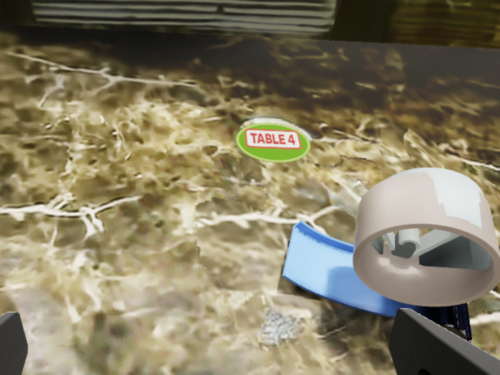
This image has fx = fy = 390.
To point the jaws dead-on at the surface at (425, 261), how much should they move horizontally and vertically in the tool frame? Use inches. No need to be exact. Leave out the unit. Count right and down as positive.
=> 6, 4
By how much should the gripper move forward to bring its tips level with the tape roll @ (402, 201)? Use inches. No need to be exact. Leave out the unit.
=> 5
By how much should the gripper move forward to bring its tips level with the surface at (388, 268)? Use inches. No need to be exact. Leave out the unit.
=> 6
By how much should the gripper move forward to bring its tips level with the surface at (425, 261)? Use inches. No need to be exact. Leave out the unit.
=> 6
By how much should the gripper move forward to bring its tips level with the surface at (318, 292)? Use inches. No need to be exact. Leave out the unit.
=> 6
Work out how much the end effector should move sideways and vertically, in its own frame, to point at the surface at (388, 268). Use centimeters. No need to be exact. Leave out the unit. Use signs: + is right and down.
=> 13, 10
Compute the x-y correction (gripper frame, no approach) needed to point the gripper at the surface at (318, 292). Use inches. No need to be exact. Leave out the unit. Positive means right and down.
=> 3, 5
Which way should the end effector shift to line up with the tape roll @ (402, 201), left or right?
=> right
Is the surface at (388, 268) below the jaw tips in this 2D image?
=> no
